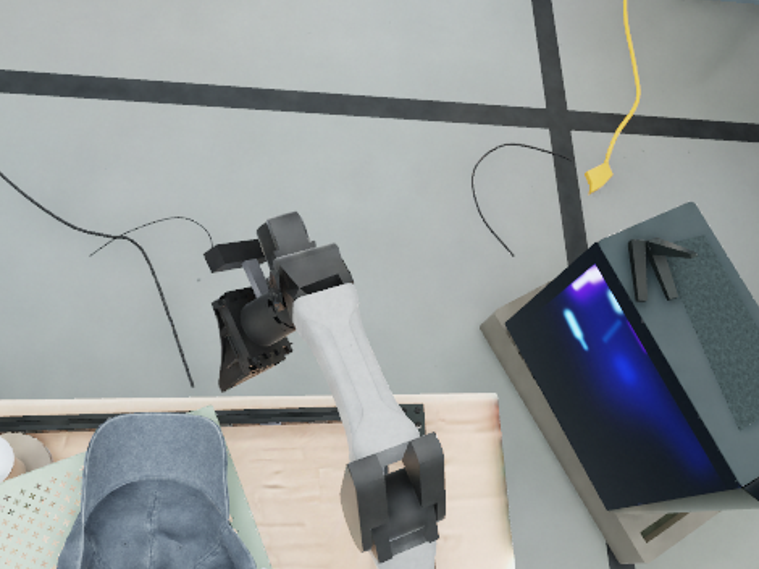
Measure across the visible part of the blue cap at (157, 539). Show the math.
Actual span ≈ 17.5 cm
Edge pixels: (66, 539), (240, 539)
Span in the image = 240 - 66 = 174 px
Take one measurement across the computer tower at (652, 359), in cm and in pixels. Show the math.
Actual span ≈ 56.0 cm
Edge pixels: (586, 250), (744, 508)
Span in the image = √((744 - 586)² + (508 - 250)²) = 303 px
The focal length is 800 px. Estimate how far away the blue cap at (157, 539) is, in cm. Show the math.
Distance = focal length · actual span / span in the image = 800 · 17.5 / 174 = 80.5 cm
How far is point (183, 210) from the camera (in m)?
2.07
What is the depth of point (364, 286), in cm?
210.6
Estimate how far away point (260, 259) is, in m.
0.98
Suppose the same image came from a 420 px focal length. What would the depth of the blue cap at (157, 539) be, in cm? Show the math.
Distance = focal length · actual span / span in the image = 420 · 17.5 / 174 = 42.2 cm
